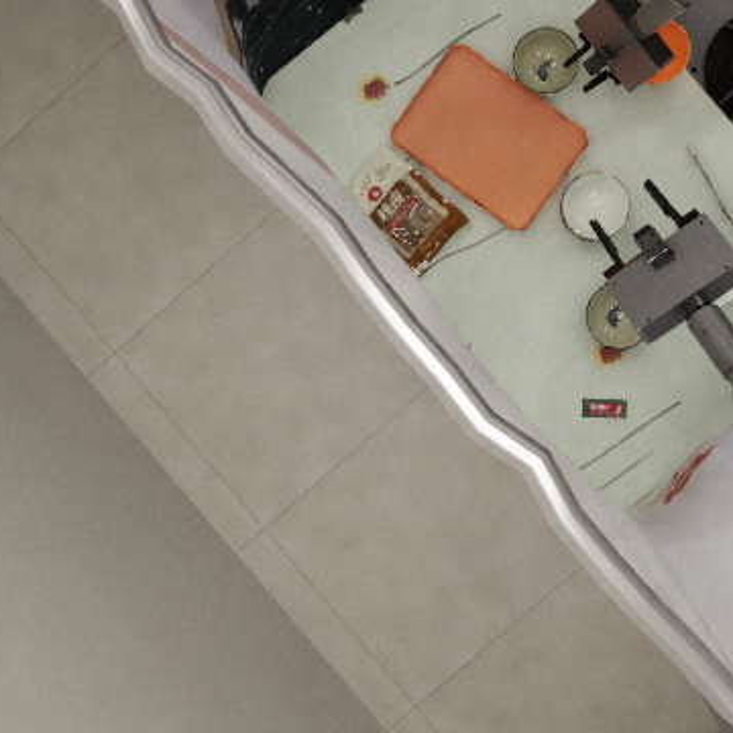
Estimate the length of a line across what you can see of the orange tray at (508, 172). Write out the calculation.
True size ≈ 30.0 cm
Opposite edges: (420, 87), (557, 186)
Size in the image = √((557 − 420)² + (186 − 87)²) = 169 px
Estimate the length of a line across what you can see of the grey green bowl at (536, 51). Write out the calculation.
True size ≈ 11.4 cm
Opposite edges: (546, 26), (546, 95)
Size in the image = 95 − 26 = 69 px
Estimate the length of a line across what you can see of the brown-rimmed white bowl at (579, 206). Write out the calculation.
True size ≈ 11.5 cm
Opposite edges: (562, 205), (631, 205)
Size in the image = 631 − 562 = 69 px
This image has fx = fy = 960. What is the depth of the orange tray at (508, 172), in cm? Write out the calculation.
Depth = focal length × true size ÷ size in the image = 960 × 30.0 ÷ 169 = 170.4 cm
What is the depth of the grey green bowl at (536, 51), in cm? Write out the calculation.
Depth = focal length × true size ÷ size in the image = 960 × 11.4 ÷ 69 = 158.6 cm
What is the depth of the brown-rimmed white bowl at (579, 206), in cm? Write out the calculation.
Depth = focal length × true size ÷ size in the image = 960 × 11.5 ÷ 69 = 160.0 cm
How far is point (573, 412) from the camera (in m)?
1.700
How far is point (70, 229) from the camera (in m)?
2.500
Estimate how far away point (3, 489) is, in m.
1.749
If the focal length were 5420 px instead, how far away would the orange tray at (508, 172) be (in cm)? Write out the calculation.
Depth = focal length × true size ÷ size in the image = 5420 × 30.0 ÷ 169 = 962.1 cm
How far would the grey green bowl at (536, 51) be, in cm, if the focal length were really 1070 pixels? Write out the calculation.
Depth = focal length × true size ÷ size in the image = 1070 × 11.4 ÷ 69 = 176.8 cm
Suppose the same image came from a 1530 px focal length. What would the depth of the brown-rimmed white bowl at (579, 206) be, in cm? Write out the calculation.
Depth = focal length × true size ÷ size in the image = 1530 × 11.5 ÷ 69 = 255.0 cm
